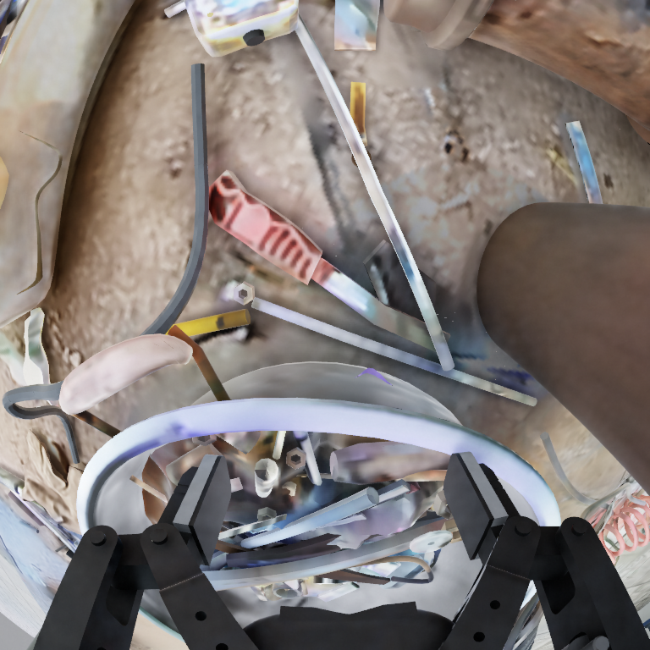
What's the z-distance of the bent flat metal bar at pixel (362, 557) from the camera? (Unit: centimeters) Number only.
19
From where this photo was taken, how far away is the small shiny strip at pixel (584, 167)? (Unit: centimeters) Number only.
19
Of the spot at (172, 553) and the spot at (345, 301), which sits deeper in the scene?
spot at (345, 301)
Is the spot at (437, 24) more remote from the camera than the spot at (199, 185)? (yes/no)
No.
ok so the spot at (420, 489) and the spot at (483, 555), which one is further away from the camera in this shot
spot at (420, 489)
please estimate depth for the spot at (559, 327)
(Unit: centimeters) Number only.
13
